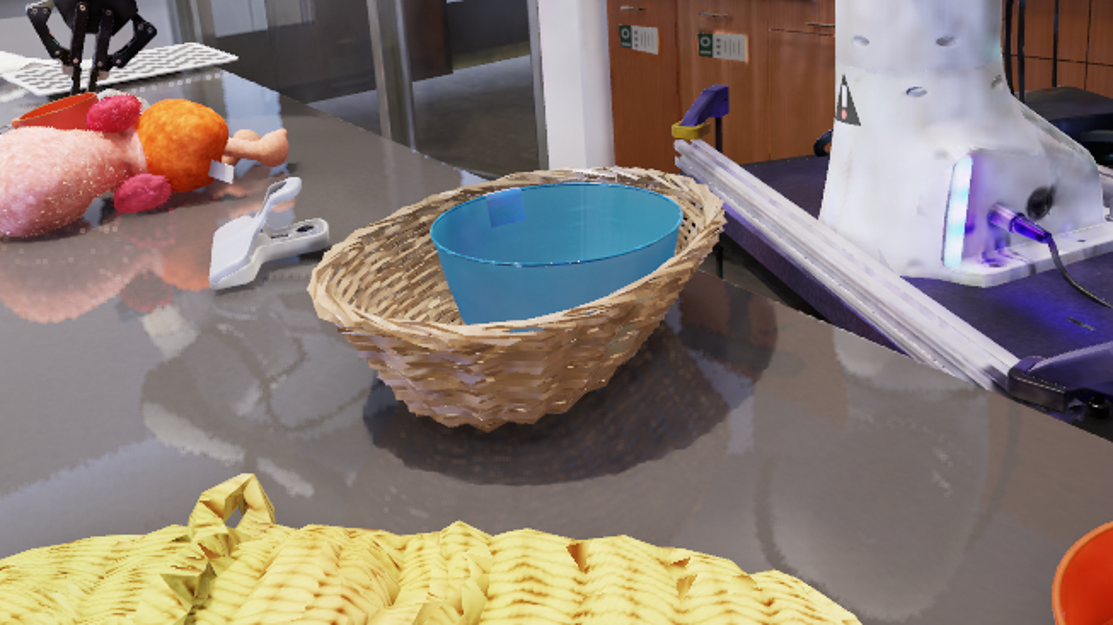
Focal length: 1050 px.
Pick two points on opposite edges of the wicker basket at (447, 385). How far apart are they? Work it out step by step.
Real size ~ 16.5 cm
Edge pixels: (358, 353), (722, 225)
Apparent size = sqrt((722 - 358)**2 + (353 - 225)**2) = 386 px
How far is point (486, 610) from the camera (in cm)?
27.9
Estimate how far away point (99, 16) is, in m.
1.106
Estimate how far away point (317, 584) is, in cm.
25.4
